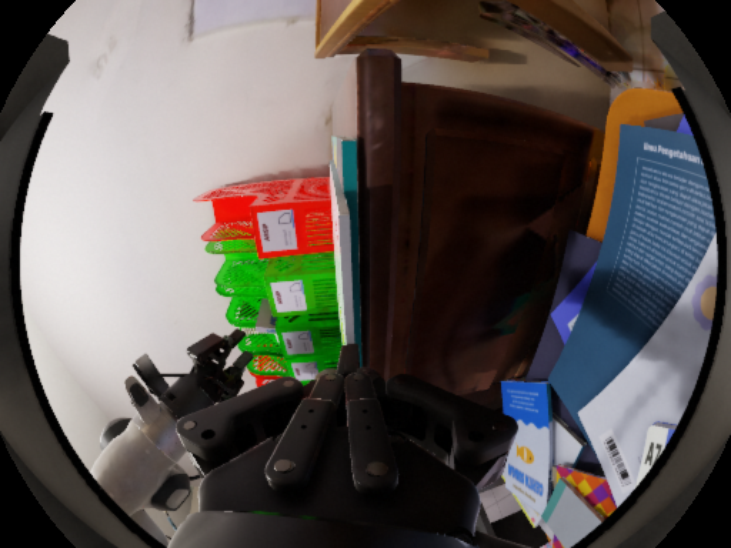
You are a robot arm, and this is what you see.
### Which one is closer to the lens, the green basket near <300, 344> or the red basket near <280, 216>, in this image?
red basket

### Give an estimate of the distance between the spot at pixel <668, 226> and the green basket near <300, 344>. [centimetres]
52.5

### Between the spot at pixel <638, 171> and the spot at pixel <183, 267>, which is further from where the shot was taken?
spot at pixel <183, 267>

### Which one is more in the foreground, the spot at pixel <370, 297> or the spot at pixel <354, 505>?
spot at pixel <354, 505>

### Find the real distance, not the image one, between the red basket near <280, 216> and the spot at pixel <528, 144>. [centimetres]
31.4

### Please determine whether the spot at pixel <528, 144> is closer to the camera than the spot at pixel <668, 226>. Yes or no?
No

